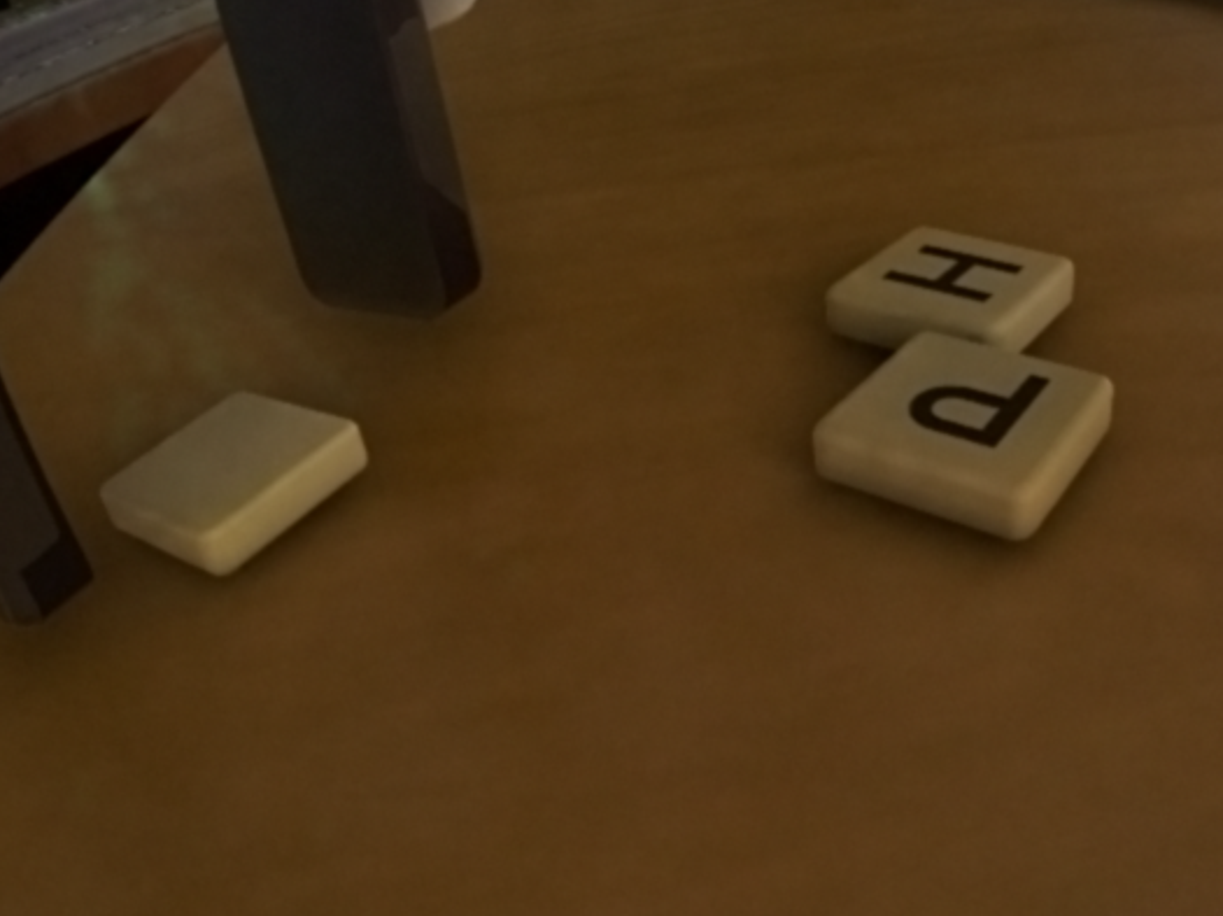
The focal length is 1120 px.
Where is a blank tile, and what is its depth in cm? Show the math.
Position in the image: (192, 478)
Edge pixels: (148, 542), (321, 412)
Apparent size = √((321 − 148)² + (542 − 412)²) = 216 px
True size ≈ 2.0 cm
Depth = focal length × true size / apparent size = 1120 × 2.0 / 216 = 10.4 cm
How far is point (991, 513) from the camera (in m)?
0.076
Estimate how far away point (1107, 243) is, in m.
0.114
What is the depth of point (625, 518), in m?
0.088
